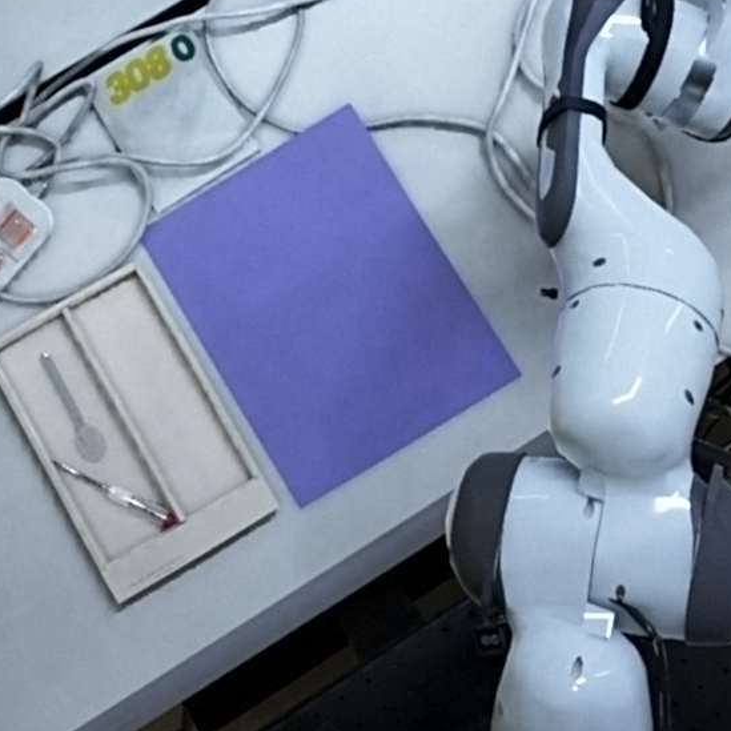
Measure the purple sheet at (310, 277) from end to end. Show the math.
Actual size ≈ 32.4 cm
Opposite edges: (243, 167), (411, 443)
Size in pixels = √((411 − 243)² + (443 − 167)²) = 323 px
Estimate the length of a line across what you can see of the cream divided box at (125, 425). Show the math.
Actual size ≈ 28.4 cm
Opposite edges: (56, 303), (199, 556)
Size in pixels = √((199 − 56)² + (556 − 303)²) = 291 px
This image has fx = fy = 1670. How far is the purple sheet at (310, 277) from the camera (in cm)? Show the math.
Depth = focal length × actual size ÷ size in pixels = 1670 × 32.4 ÷ 323 = 167.5 cm
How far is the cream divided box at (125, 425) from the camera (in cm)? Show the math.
Depth = focal length × actual size ÷ size in pixels = 1670 × 28.4 ÷ 291 = 163.0 cm
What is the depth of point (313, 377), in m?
1.682
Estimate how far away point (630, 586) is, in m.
1.109
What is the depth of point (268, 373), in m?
1.681
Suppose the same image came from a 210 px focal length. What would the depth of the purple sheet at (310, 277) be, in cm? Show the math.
Depth = focal length × actual size ÷ size in pixels = 210 × 32.4 ÷ 323 = 21.1 cm
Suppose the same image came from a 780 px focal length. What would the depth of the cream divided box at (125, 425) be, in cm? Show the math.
Depth = focal length × actual size ÷ size in pixels = 780 × 28.4 ÷ 291 = 76.1 cm
